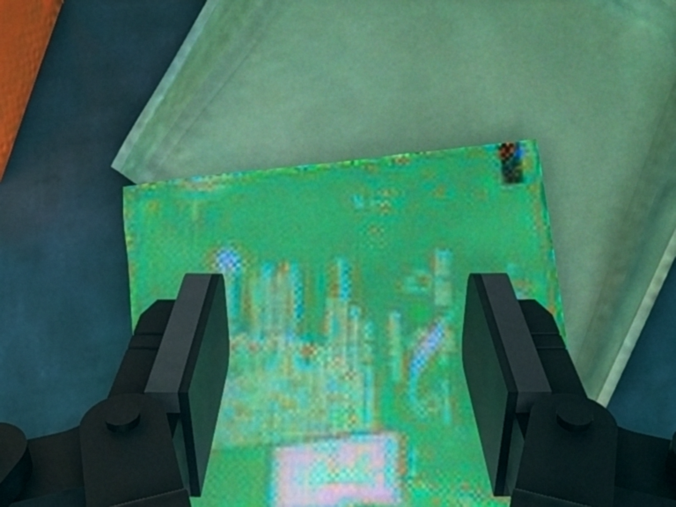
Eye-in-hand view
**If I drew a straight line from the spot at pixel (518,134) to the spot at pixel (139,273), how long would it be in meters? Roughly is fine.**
0.10 metres

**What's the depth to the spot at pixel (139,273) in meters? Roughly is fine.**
0.19 metres

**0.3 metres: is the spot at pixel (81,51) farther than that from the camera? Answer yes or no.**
no

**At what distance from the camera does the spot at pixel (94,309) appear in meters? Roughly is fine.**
0.19 metres

